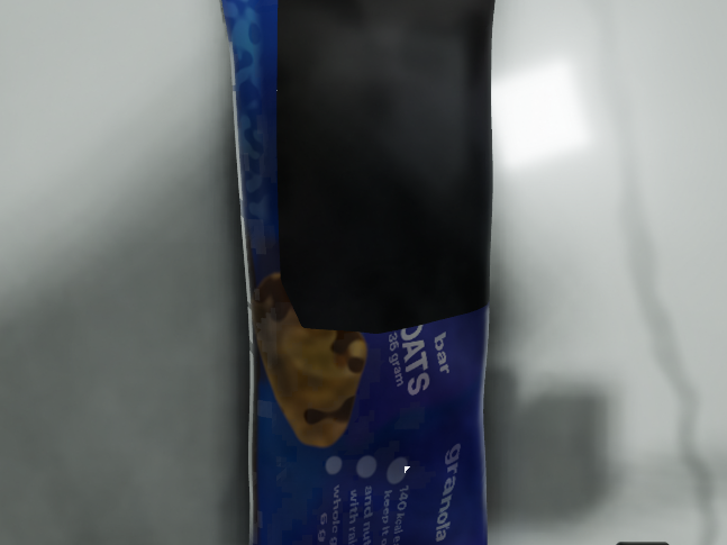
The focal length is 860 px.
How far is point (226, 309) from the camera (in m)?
0.169
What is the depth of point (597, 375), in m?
0.172
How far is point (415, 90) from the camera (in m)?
0.149
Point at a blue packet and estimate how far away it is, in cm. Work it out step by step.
Location: (335, 173)
Opposite edges: (245, 270), (489, 259)
Span in pixels = √((489 - 245)² + (270 - 259)²) = 244 px
Physical span ≈ 4.5 cm
Distance from the camera = focal length × physical span / span in pixels = 860 × 4.5 / 244 = 15.9 cm
